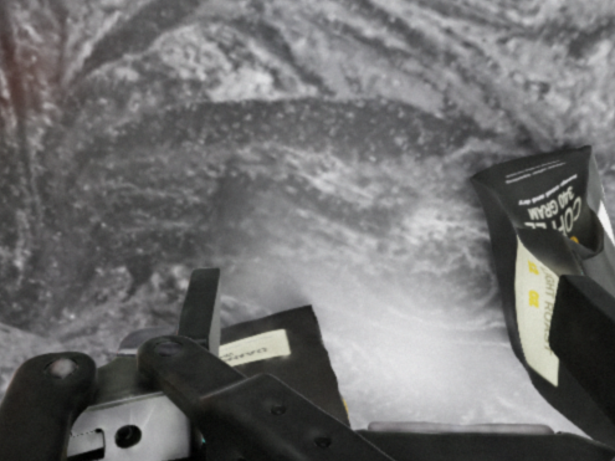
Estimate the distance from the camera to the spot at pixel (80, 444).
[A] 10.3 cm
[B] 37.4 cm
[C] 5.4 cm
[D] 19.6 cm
[A] 10.3 cm
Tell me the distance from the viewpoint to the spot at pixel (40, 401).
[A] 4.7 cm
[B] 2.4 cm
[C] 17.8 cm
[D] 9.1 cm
[D] 9.1 cm
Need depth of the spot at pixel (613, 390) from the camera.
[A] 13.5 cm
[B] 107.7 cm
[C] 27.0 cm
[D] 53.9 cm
[A] 13.5 cm
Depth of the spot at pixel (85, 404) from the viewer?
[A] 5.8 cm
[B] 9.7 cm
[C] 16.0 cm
[B] 9.7 cm
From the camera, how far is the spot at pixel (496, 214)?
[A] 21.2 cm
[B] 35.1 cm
[B] 35.1 cm
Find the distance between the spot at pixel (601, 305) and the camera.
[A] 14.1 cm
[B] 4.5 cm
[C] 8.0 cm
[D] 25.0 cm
[A] 14.1 cm
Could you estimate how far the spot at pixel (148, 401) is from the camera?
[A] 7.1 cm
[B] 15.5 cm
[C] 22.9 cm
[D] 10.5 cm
[D] 10.5 cm
